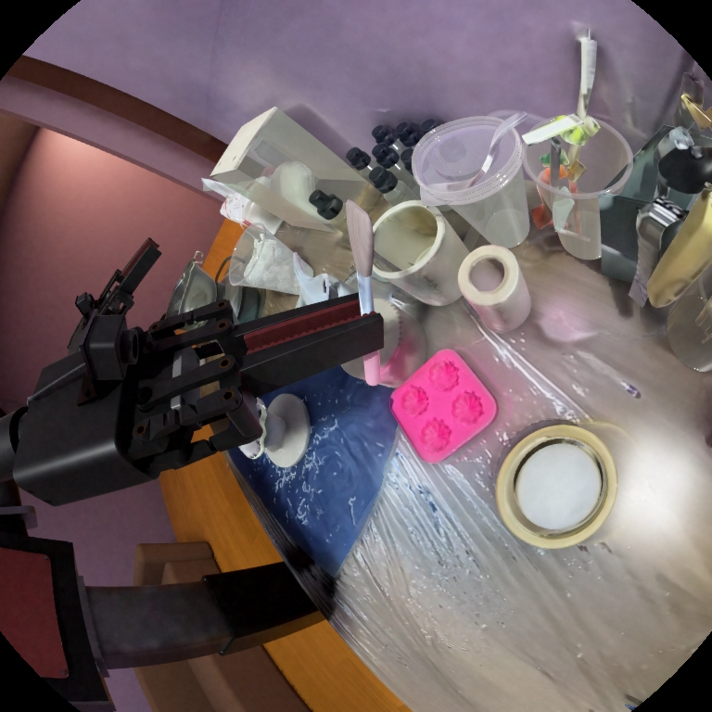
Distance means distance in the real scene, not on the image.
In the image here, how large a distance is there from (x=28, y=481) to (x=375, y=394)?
1.017ft

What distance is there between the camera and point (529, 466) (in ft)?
0.626

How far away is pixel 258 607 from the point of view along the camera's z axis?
18.25 inches

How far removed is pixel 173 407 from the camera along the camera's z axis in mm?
126

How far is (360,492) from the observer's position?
30.8 cm

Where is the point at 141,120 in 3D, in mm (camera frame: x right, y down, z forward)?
(-584, -642, 523)

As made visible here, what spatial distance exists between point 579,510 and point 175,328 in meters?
0.291

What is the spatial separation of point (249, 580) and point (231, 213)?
791 mm

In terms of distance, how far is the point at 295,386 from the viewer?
41.7cm

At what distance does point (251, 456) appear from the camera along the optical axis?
1.168 ft

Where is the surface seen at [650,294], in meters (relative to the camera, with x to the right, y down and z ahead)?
(0.183, -0.038, 0.128)

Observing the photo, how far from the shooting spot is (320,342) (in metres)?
0.148

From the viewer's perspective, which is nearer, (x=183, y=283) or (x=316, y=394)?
(x=316, y=394)

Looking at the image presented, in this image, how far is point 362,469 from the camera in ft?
1.027

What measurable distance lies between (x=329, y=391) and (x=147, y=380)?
0.248 meters

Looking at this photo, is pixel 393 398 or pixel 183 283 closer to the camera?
pixel 393 398

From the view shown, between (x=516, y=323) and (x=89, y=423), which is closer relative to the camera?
(x=89, y=423)
